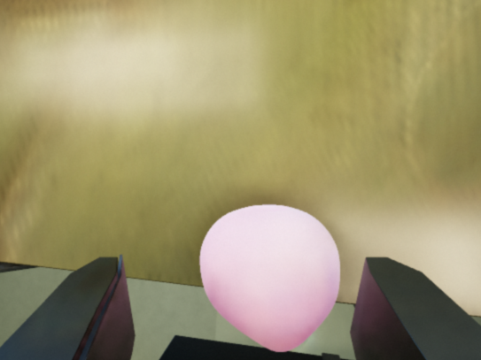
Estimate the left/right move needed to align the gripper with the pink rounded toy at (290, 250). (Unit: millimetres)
right: 12 millimetres

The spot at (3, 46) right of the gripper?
no

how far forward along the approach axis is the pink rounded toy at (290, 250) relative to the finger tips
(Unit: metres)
0.008 metres

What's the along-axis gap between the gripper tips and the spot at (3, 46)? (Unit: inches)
3.7 inches

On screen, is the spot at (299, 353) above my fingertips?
no

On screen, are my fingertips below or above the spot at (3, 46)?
below

